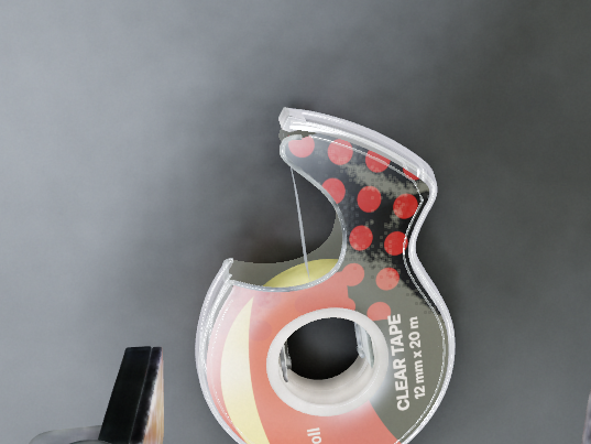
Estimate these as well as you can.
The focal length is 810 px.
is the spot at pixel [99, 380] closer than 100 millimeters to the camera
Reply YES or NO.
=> NO
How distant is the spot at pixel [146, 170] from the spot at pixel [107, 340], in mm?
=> 49 millimeters
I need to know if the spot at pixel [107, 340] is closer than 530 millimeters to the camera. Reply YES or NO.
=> YES
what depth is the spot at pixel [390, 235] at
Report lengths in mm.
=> 193 millimeters
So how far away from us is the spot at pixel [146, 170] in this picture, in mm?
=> 203 millimeters
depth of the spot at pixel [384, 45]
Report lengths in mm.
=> 199 millimeters
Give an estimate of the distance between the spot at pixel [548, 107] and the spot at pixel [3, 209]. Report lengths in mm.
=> 140 millimeters
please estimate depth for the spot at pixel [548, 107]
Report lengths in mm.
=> 207 millimeters
